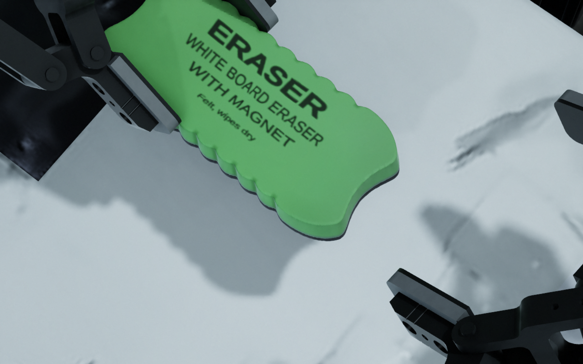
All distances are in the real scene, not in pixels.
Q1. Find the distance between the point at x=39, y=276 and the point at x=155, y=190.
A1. ~63mm

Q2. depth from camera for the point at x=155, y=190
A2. ~592mm

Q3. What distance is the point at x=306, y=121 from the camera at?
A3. ~517mm

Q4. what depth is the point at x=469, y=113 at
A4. ~603mm

